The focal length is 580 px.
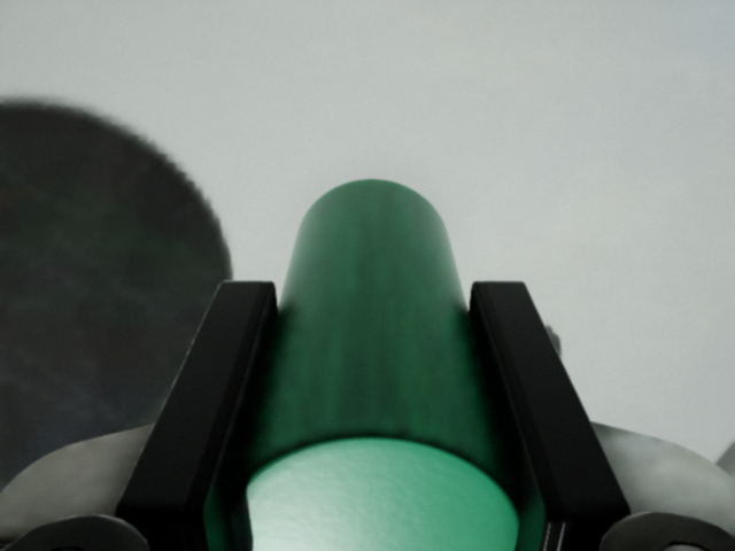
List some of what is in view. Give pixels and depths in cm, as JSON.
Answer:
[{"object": "green cylinder", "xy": [378, 281], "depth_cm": 6.9}]

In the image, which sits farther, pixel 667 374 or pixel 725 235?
pixel 667 374

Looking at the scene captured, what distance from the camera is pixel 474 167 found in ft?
0.47

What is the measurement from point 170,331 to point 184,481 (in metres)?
0.12

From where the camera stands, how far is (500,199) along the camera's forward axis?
0.15m

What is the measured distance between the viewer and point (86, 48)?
128 mm

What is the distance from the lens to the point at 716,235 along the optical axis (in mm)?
152

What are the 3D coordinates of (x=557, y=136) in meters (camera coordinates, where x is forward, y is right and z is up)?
(0.138, 0.045, 0.033)

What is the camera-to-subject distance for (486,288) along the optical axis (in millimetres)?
73

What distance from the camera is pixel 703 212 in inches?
5.85

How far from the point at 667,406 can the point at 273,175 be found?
139 mm

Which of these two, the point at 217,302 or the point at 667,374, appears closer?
the point at 217,302

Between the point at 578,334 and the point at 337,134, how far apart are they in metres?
0.09

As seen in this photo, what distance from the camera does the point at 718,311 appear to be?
6.43 inches

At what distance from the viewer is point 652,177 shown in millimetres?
144

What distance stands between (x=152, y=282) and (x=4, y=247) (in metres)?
0.04

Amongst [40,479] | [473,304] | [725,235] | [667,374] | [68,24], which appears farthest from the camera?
[667,374]

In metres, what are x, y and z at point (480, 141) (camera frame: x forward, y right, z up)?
(0.139, 0.027, 0.032)
